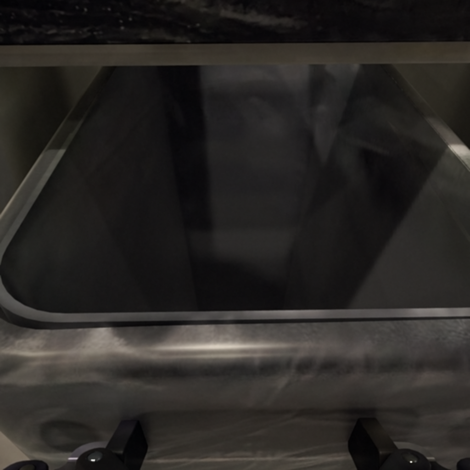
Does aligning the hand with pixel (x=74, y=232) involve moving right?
no
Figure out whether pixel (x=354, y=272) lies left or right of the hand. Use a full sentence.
To center on pixel (x=354, y=272), the arm must translate right.
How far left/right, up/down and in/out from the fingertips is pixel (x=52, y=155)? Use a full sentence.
To touch pixel (x=52, y=155), the robot must shift its gripper 11.7 cm left, 12.8 cm up and 6.2 cm forward.
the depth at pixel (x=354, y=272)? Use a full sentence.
The range from the camera to pixel (x=354, y=272) is 41.4 cm.
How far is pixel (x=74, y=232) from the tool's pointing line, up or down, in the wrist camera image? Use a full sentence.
In the end effector frame, the vertical misalignment between the approach axis and pixel (x=74, y=232) is 8.1 cm up.
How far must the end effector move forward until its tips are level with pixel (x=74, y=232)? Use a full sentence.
Moving straight along its axis, the tool tip reaches the level of pixel (x=74, y=232) after 7.2 cm.
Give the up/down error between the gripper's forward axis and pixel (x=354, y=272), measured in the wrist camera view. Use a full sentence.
On the wrist cam picture, pixel (x=354, y=272) is away from where the fingers aim, vertically, by 3.4 cm up.
